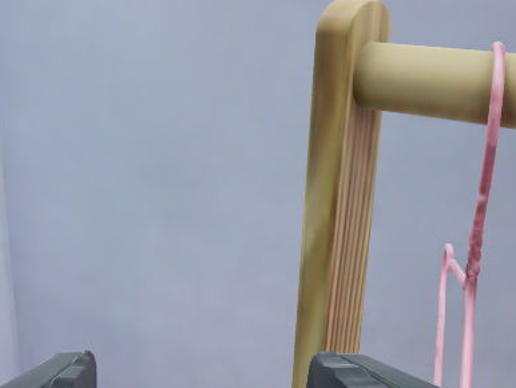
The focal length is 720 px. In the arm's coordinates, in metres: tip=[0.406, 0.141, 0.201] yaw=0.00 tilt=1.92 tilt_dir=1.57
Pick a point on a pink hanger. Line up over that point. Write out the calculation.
Pink hanger: pixel (485, 179)
Spot straight below the gripper: below the picture
Offset right in the picture: about 0.118 m
Offset up in the picture: about 0.189 m
Picture right, in the arm's axes = (cos(yaw), sin(yaw)) = (cos(0.00), sin(0.00)) = (1.000, 0.000)
Picture up, in the arm's axes = (-sin(yaw), cos(yaw)) = (0.000, 1.000)
Move = offset right * picture right + offset up * picture up = 0.118 * (1.000, 0.000) + 0.189 * (0.000, 1.000) = (0.118, 0.189) m
New position = tip + move = (0.406, 0.141) + (0.118, 0.189) = (0.524, 0.330) m
Length of the move = sqrt(0.118^2 + 0.189^2) = 0.223 m
Lined up to begin with (within 0.02 m)? 0.223 >= 0.02, so no
